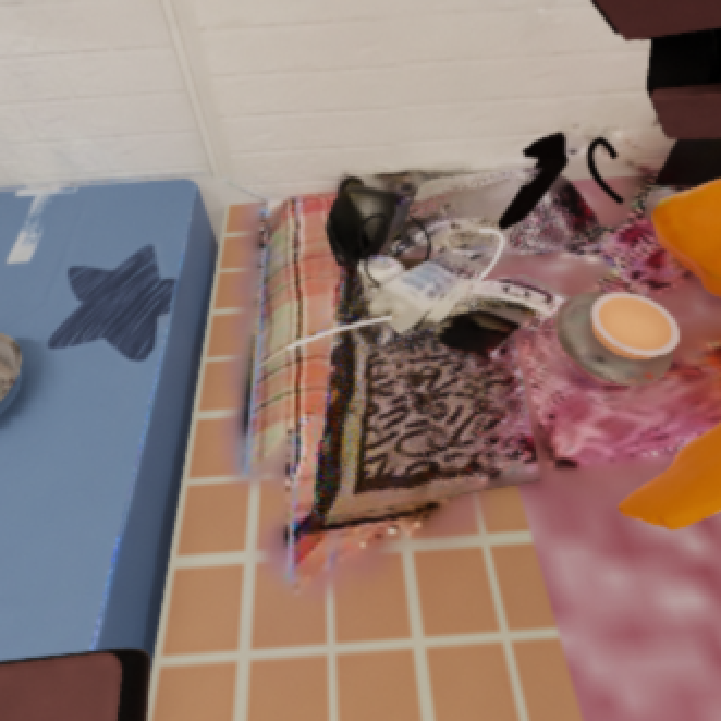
Estimate depth: the patterned mat near <465, 432>. (in cm) Digits only.
69.0
Along the viewing direction, how far away is the surface at <543, 319>? (in cm) Digits only.
76.5
How far off is the surface at <656, 486> from whoever took this picture? (in cm) Digits only.
55.9
Distance of the surface at <367, 192> relative to the patterned mat near <465, 432>? (in cm) Digits only.
44.1
Can you tell how far the surface at <613, 325> is from the camera? (in cm) Digits only.
69.5
